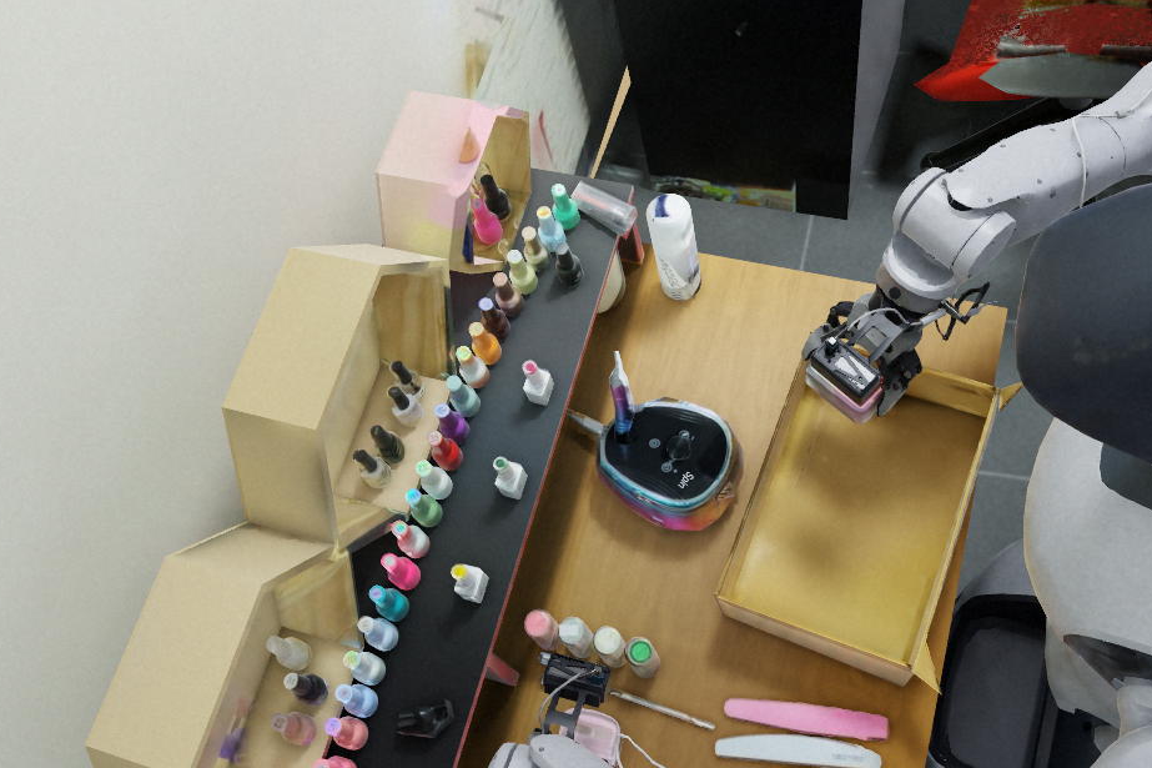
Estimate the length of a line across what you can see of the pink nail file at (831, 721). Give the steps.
Actual size ≈ 18.1 cm
Edges: (724, 709), (889, 728)
Size in the image = sqrt((889 - 724)^2 + (728 - 709)^2) = 166 px
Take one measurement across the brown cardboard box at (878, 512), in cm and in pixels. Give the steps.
Actual size ≈ 22.9 cm
Edges: (756, 480), (958, 533)
Size in the image = sqrt((958 - 756)^2 + (533 - 480)^2) = 209 px
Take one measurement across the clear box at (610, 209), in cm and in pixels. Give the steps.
Actual size ≈ 8.7 cm
Edges: (575, 188), (633, 224)
Size in the image = sqrt((633 - 575)^2 + (224 - 188)^2) = 68 px
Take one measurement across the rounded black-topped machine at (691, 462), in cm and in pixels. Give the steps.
Actual size ≈ 17.4 cm
Edges: (597, 473), (743, 456)
Size in the image = sqrt((743 - 597)^2 + (473 - 456)^2) = 147 px
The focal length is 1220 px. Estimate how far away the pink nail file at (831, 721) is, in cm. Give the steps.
Depth = focal length * actual size / size in the image = 1220 * 18.1 / 166 = 133.0 cm
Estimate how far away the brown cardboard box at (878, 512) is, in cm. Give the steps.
Depth = focal length * actual size / size in the image = 1220 * 22.9 / 209 = 133.7 cm
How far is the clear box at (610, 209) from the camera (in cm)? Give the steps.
Depth = focal length * actual size / size in the image = 1220 * 8.7 / 68 = 156.1 cm
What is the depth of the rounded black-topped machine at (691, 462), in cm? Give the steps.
Depth = focal length * actual size / size in the image = 1220 * 17.4 / 147 = 144.4 cm
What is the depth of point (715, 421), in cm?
144.3
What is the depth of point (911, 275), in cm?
124.4
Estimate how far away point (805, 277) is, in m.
1.61
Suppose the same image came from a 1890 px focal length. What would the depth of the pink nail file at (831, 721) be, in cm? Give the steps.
Depth = focal length * actual size / size in the image = 1890 * 18.1 / 166 = 206.1 cm
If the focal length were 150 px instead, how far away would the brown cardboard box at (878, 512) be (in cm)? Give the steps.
Depth = focal length * actual size / size in the image = 150 * 22.9 / 209 = 16.4 cm
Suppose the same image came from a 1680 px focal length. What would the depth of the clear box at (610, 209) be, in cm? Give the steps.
Depth = focal length * actual size / size in the image = 1680 * 8.7 / 68 = 214.9 cm
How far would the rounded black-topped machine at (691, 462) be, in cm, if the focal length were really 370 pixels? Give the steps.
Depth = focal length * actual size / size in the image = 370 * 17.4 / 147 = 43.8 cm
